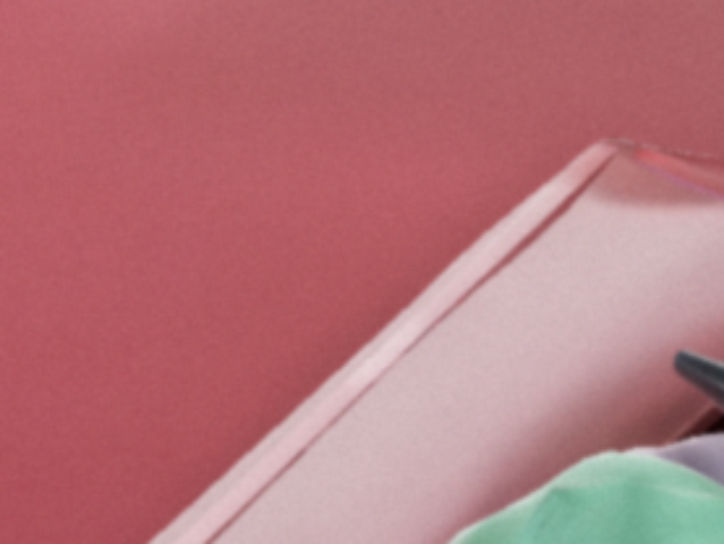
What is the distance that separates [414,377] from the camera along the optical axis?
1.824ft

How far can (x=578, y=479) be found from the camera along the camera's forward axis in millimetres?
465

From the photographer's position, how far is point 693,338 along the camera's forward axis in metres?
0.56

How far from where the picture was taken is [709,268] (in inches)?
22.51

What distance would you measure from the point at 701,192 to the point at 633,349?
0.04 meters

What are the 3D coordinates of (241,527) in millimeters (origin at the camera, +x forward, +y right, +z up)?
(532, -11, -24)

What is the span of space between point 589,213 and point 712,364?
0.10m

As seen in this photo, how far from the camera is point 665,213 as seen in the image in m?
0.59

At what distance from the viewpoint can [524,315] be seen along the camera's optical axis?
1.861 feet

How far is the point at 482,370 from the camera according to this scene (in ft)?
1.82

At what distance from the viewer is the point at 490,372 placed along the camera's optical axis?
1.823ft

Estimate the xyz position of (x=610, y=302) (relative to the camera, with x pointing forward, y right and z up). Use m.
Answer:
(0.568, 0.025, -0.003)

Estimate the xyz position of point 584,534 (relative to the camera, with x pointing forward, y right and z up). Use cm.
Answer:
(46.1, 1.8, -2.2)

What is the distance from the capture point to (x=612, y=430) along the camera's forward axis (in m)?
0.54
